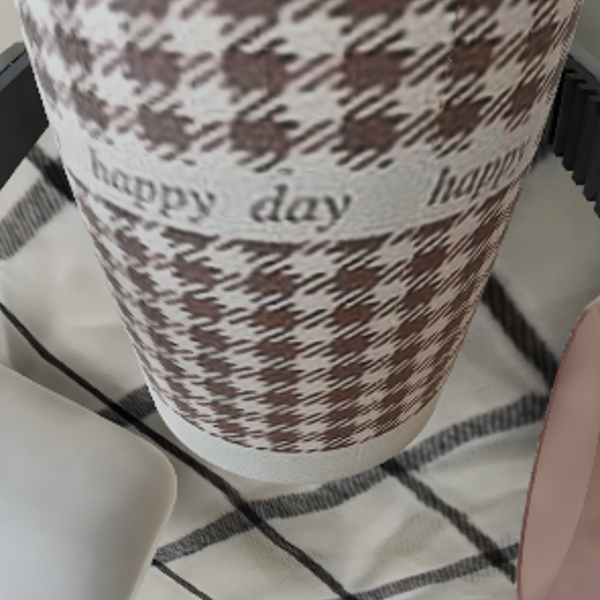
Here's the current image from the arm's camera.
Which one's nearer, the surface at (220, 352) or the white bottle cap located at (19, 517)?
the surface at (220, 352)

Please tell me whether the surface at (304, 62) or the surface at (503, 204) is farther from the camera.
the surface at (503, 204)

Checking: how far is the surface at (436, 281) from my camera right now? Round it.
7 centimeters

